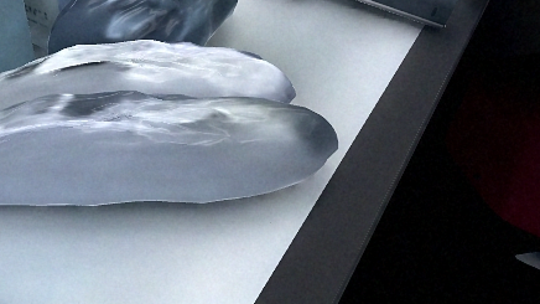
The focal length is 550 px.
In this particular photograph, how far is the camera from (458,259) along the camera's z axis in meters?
1.273

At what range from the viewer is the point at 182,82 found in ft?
1.130

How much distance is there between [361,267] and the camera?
1222 millimetres

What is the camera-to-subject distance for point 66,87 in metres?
0.329

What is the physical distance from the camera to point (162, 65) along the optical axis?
34.4 cm

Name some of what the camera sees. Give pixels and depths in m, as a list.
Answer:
- bagged fan (76, 168): 0.281 m

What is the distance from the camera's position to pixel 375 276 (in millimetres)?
1214

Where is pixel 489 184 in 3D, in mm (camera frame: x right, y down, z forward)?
(372, 50, 1106)

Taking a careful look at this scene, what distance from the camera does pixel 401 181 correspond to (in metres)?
1.398

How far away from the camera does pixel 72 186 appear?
289 mm
